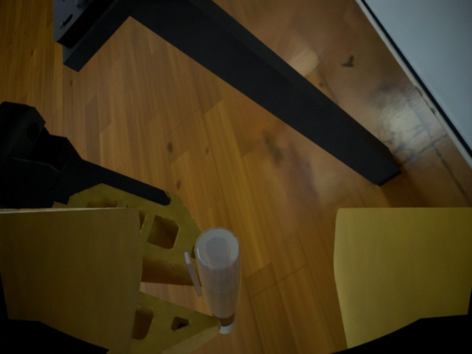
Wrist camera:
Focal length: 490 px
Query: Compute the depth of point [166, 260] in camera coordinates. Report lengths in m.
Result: 0.169
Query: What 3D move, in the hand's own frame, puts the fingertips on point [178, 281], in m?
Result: 0.023 left, 0.057 down and 0.077 forward
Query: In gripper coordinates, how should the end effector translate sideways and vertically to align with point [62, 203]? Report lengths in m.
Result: 0.060 left and 0.020 down
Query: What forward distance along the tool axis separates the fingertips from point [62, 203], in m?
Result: 0.064
